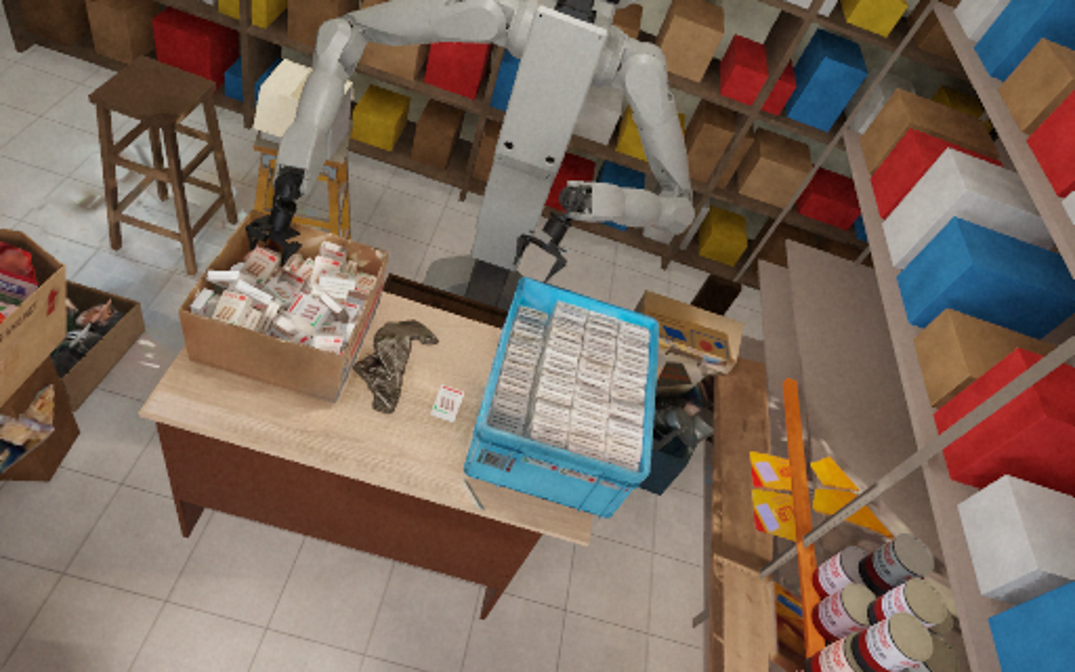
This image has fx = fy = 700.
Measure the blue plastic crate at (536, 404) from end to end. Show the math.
True size ≈ 58.6 cm
Edges: (546, 499), (605, 302)
Size in the image = sqrt((605 - 546)^2 + (499 - 302)^2) = 206 px
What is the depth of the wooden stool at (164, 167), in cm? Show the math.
True size ≈ 68.0 cm
Edges: (148, 56), (175, 239)
Size in the image = sqrt((175 - 148)^2 + (239 - 56)^2) = 185 px
Distance from the camera = focal length * true size / size in the image = 700 * 68.0 / 185 = 257.3 cm
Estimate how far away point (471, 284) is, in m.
2.45
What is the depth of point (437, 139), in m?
3.55
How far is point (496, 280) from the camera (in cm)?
241.2
